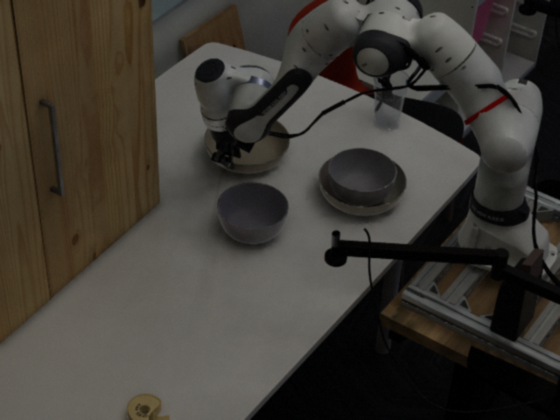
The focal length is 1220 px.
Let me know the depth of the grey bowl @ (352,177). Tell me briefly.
10.0 ft.

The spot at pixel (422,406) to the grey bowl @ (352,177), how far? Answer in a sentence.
That's roughly 2.6 ft.

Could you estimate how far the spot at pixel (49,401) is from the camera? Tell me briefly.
About 8.2 ft.

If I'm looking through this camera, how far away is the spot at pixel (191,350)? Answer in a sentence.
I'd estimate 8.6 ft.

